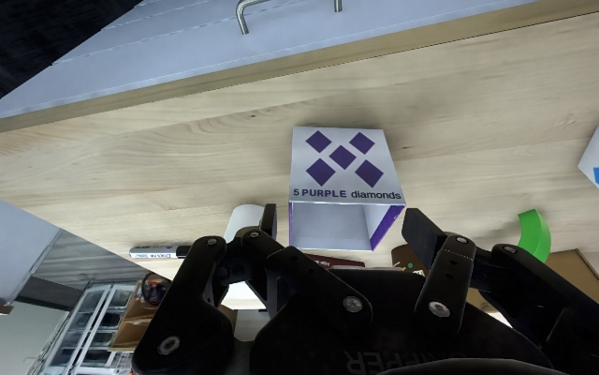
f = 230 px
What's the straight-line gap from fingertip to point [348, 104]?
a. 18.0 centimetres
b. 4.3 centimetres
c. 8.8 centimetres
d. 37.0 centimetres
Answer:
c
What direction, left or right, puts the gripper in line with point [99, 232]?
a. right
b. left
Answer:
b
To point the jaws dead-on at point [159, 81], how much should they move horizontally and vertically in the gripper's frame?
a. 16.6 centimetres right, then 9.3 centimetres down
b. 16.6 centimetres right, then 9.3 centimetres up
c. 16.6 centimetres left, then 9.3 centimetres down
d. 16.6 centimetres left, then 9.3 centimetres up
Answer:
d
